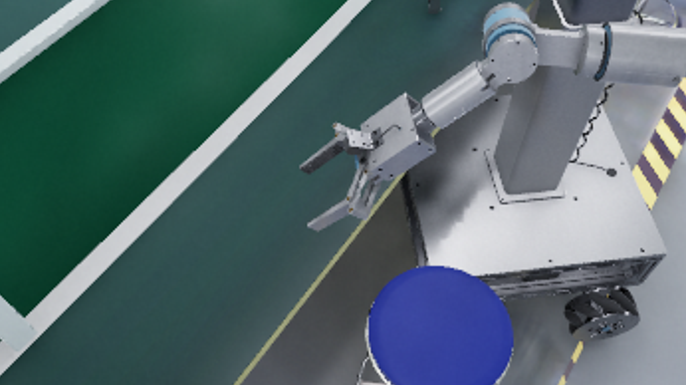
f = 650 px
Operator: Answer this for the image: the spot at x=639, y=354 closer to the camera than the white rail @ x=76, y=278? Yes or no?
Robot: No.
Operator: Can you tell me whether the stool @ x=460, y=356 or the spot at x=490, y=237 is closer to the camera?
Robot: The stool @ x=460, y=356.
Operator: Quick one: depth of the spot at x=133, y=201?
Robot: 1.16 metres.
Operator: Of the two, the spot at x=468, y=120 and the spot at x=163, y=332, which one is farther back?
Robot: The spot at x=468, y=120.
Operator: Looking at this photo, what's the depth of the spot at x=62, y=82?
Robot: 1.33 metres.
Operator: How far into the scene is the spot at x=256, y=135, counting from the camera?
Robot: 1.22 metres.
